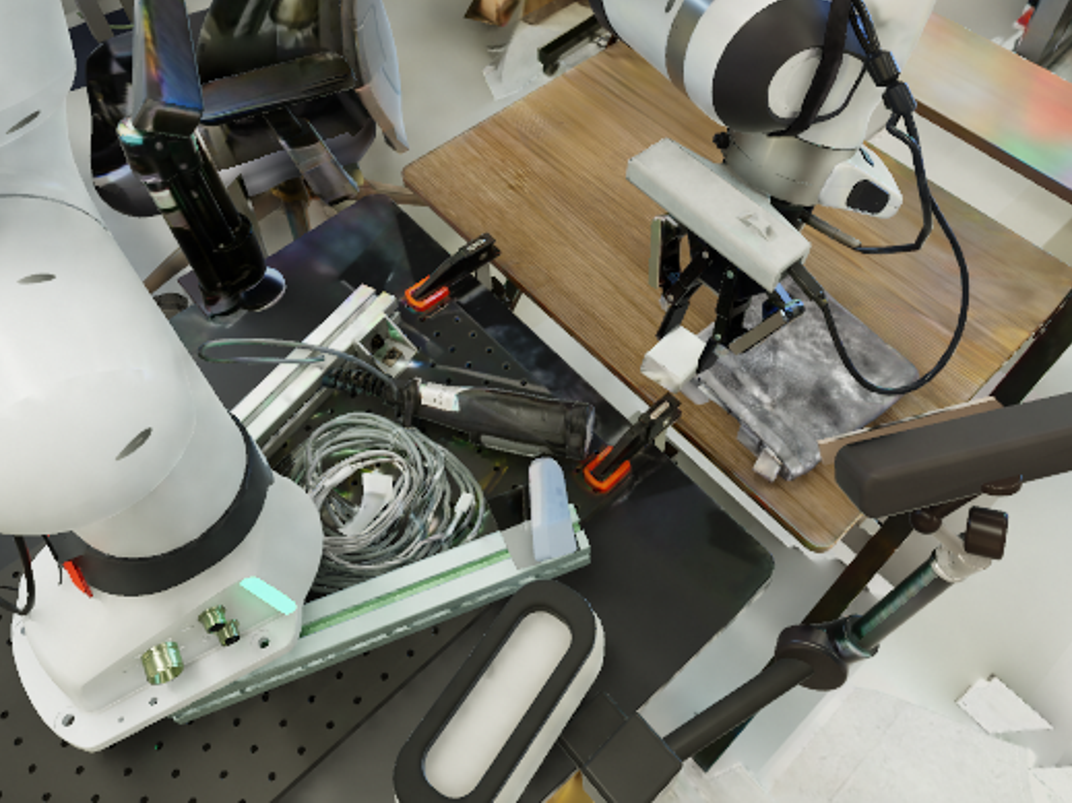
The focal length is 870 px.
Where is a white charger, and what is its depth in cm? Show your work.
Location: (674, 370)
Opposite edges: (655, 380), (698, 337)
Size in pixels = sqrt((698 - 655)^2 + (380 - 337)^2) = 61 px
True size: about 5.3 cm
Depth = focal length * true size / size in pixels = 870 * 5.3 / 61 = 75.6 cm
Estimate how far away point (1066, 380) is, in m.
1.68
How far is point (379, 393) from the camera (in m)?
0.78
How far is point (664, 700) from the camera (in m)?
1.34
